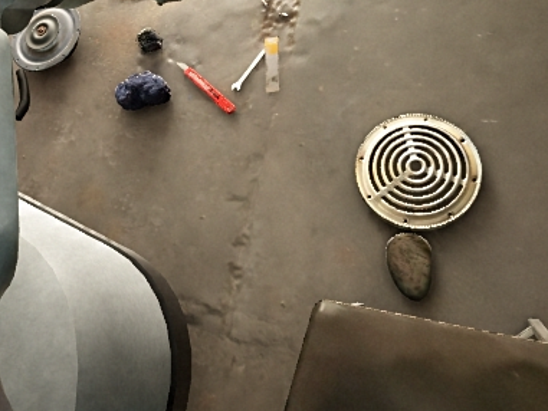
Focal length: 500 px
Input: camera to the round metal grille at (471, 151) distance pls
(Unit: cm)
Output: 61.6 cm
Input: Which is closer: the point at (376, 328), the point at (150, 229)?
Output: the point at (376, 328)
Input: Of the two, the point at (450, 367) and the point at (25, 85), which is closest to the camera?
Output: the point at (25, 85)
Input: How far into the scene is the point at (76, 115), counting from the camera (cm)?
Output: 78.4 cm
